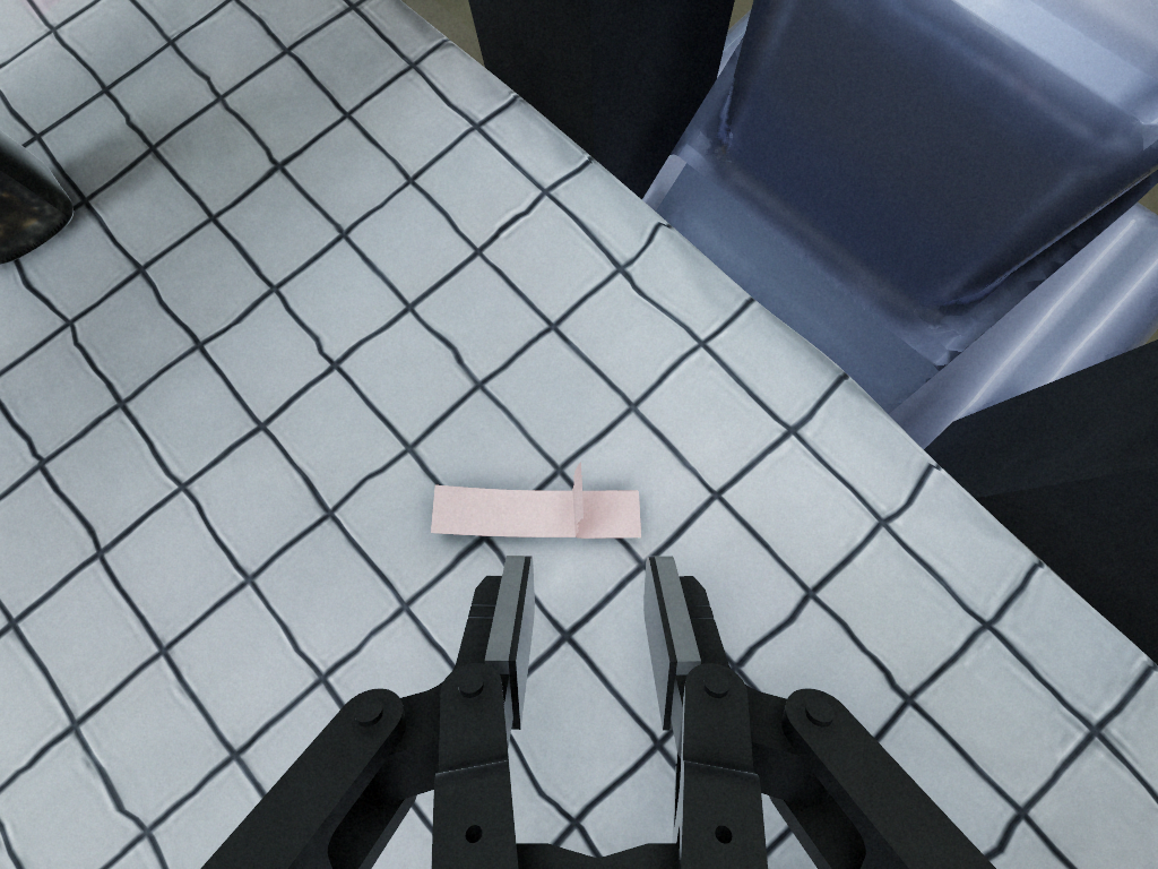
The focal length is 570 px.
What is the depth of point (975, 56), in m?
0.24
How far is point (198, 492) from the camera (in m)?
0.22
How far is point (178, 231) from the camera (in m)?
0.25
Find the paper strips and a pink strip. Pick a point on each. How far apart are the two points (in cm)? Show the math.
Paper strips: at (558, 513), depth ≈ 21.0 cm
Pink strip: at (608, 513), depth ≈ 20.9 cm
Difference across the image ≈ 1.9 cm
Depth difference = 21.0 - 20.9 = 0.1 cm
Distance = √(difference across the image² + depth difference²) = √(1.9² + 0.1²) = 1.9 cm
